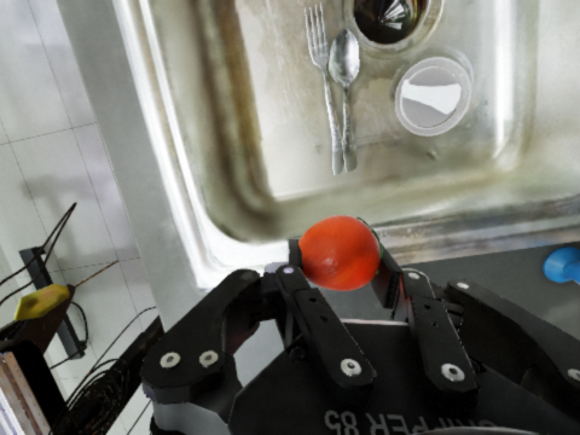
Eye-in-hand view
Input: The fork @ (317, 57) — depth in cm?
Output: 33.1 centimetres
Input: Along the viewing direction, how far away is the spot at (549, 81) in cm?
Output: 28.3 centimetres
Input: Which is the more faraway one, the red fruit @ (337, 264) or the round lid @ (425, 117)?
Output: the round lid
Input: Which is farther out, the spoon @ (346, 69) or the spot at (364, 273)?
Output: the spoon @ (346, 69)
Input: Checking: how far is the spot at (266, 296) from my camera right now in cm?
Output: 11.5 centimetres
